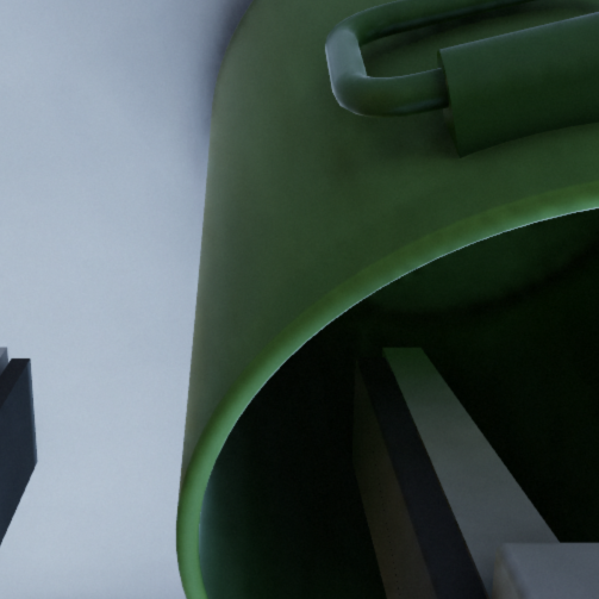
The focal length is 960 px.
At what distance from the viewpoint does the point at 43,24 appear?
14.9cm

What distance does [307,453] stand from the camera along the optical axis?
13.7 centimetres

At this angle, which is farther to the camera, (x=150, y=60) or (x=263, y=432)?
(x=150, y=60)

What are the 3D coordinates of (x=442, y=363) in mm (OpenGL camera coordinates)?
(25, -11, -168)

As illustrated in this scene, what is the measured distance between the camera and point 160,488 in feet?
0.686

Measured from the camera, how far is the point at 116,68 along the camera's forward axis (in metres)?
0.154

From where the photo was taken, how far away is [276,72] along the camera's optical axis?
0.114 metres

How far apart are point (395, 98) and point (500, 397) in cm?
9.4

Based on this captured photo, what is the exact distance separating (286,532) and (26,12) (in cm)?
8.9

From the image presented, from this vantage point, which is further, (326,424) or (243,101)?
(326,424)

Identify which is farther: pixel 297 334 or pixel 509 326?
pixel 509 326

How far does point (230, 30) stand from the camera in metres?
0.151

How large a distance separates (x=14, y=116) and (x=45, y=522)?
0.326 feet

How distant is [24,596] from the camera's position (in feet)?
0.750

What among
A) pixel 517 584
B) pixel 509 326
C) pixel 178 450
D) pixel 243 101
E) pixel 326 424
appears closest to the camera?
pixel 517 584

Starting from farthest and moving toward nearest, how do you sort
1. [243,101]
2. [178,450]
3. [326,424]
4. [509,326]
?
[178,450], [509,326], [326,424], [243,101]

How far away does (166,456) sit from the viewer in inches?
8.02

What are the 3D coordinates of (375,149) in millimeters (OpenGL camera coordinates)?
(6, 13, -83)

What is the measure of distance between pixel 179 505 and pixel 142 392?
0.112m

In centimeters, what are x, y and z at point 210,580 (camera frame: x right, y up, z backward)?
(-0.9, -2.8, -9.3)

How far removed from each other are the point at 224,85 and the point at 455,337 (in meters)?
0.065

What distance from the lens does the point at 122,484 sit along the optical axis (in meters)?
0.208

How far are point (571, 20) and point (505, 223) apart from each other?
0.057ft
